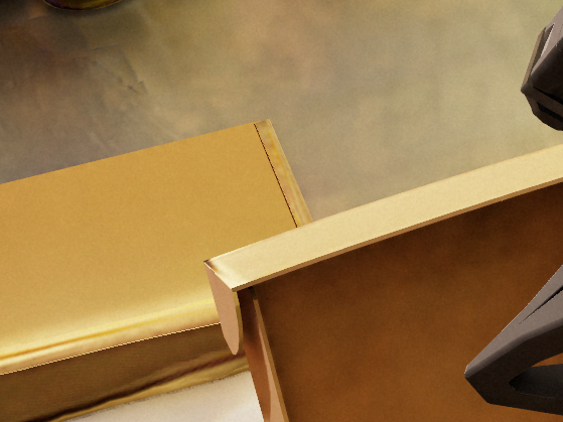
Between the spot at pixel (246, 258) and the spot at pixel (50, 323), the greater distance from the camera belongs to the spot at pixel (50, 323).
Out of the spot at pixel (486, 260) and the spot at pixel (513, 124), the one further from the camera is the spot at pixel (513, 124).
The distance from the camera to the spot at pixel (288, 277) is 482 mm.
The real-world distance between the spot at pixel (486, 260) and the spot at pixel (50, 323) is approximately 221 mm.
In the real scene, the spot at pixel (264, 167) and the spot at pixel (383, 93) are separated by 119 mm, point to point.
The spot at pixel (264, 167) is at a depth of 695 mm.
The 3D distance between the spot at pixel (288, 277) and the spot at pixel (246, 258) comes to 25 mm.
